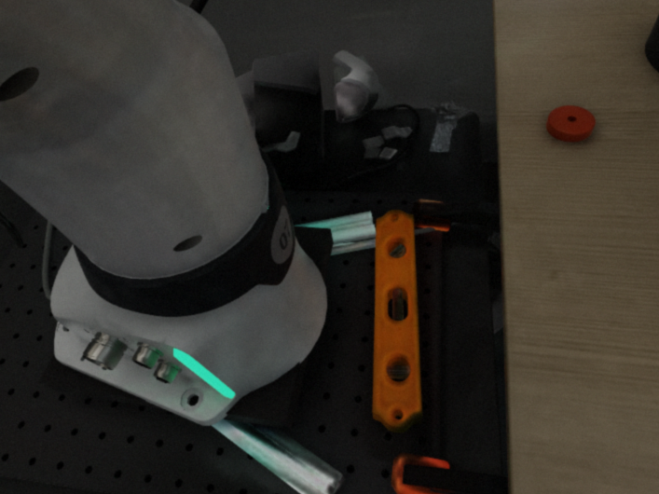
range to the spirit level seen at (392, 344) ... 357 millimetres
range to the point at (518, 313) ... 299 millimetres
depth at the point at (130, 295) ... 236 millimetres
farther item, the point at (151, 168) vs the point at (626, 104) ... the point at (626, 104)
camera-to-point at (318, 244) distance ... 394 millimetres
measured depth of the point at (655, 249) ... 313 millimetres
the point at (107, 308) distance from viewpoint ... 275 millimetres
